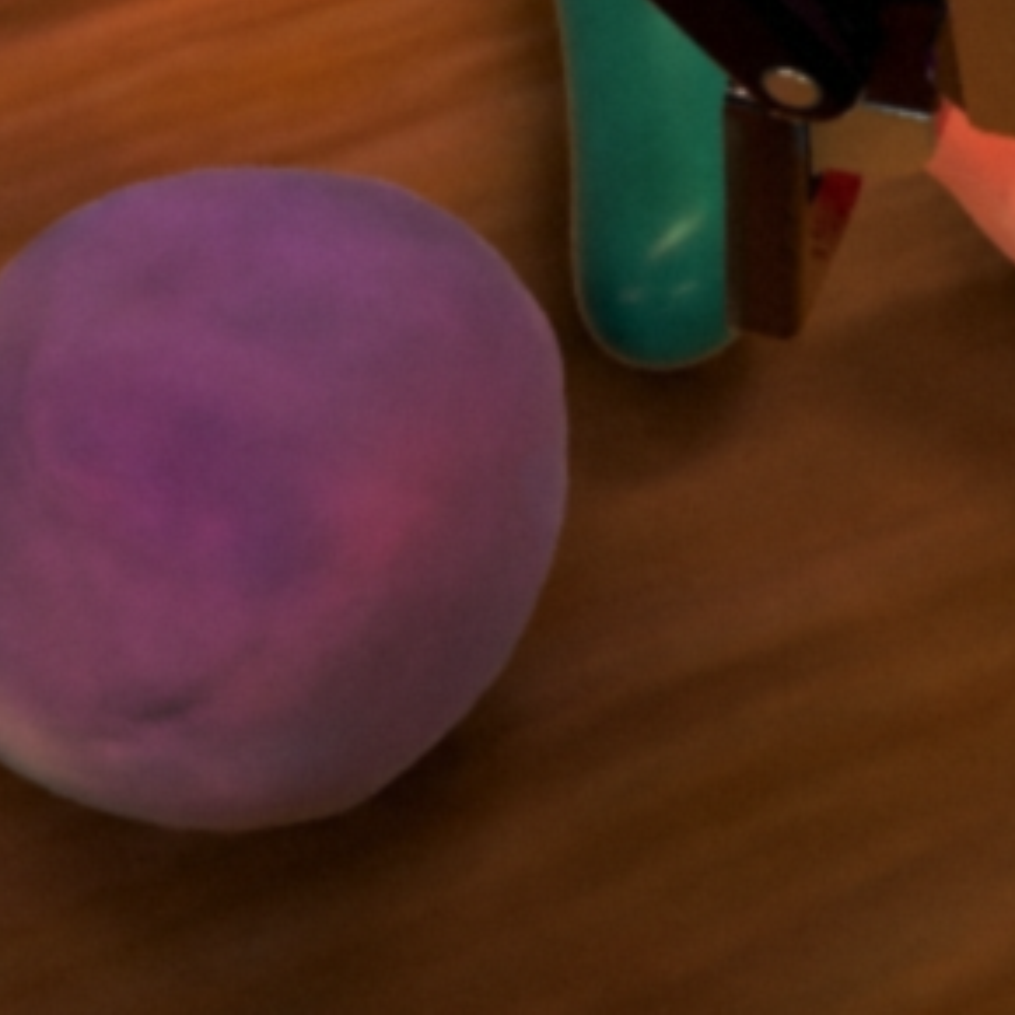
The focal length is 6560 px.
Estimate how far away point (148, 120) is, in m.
0.709
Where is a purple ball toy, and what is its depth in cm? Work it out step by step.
Pixel: (330, 386)
Edge pixels: (151, 822), (314, 172)
Apparent span = sqrt((314 - 151)^2 + (822 - 172)^2) = 670 px
Physical span: about 6.5 cm
Distance from the camera = focal length * physical span / apparent span = 6560 * 6.5 / 670 = 63.6 cm
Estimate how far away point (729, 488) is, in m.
0.683
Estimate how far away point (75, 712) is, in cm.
62.0
